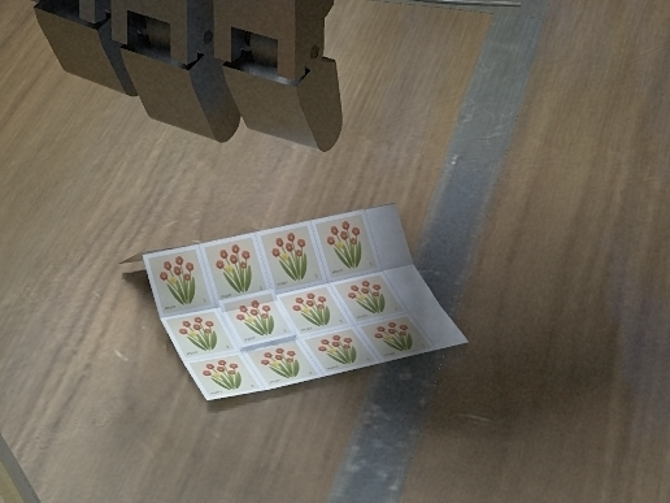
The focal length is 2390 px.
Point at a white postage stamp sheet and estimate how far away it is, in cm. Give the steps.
Pixel: (339, 260)
Opposite edges: (165, 328), (423, 278)
Size in the image = √((423 − 165)² + (328 − 278)²) = 263 px
Actual size ≈ 10.1 cm
Depth = focal length × actual size ÷ size in the image = 2390 × 10.1 ÷ 263 = 91.8 cm
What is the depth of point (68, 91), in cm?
103.3
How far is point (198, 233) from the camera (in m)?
0.936
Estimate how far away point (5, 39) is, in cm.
107.3
